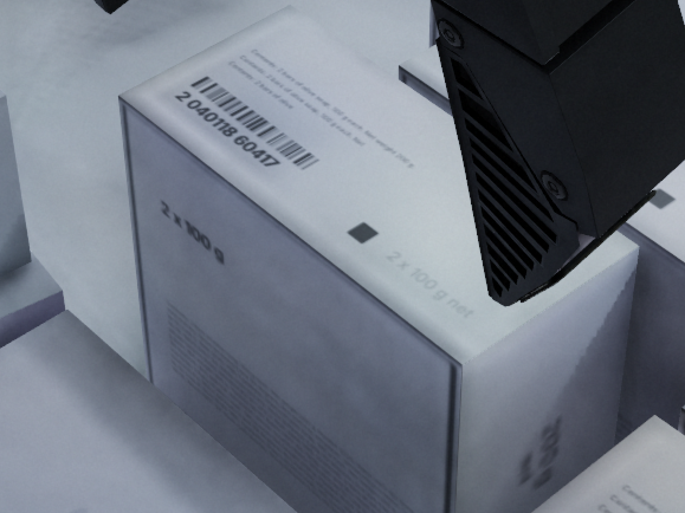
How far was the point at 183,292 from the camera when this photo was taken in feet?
1.47

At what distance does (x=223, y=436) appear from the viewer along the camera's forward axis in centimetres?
46.8

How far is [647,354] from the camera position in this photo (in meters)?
0.41

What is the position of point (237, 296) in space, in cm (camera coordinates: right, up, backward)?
(-2.2, -0.8, -42.8)

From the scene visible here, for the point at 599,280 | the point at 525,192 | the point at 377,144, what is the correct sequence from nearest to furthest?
the point at 525,192 → the point at 599,280 → the point at 377,144

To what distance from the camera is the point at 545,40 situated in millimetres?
282

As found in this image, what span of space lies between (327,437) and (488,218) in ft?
0.34

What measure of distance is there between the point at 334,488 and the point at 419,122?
0.08m

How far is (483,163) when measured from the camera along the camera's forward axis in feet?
1.06

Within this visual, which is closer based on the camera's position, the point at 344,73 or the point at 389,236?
the point at 389,236

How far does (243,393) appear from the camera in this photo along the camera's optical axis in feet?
1.47

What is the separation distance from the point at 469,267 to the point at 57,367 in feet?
0.30

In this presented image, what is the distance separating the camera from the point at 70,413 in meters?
0.42

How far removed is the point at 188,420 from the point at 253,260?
3.4cm

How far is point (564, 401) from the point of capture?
40.7cm

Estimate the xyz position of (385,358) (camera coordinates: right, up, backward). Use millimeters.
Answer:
(8, -19, -392)

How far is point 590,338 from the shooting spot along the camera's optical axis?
0.40m

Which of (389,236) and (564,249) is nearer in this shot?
(564,249)

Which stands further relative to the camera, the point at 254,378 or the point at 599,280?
the point at 254,378

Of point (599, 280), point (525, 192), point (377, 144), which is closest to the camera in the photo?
point (525, 192)

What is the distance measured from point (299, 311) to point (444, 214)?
0.04m

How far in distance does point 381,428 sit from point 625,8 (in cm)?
13.9

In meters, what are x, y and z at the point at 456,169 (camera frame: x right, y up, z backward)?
(0.022, 0.017, -0.410)
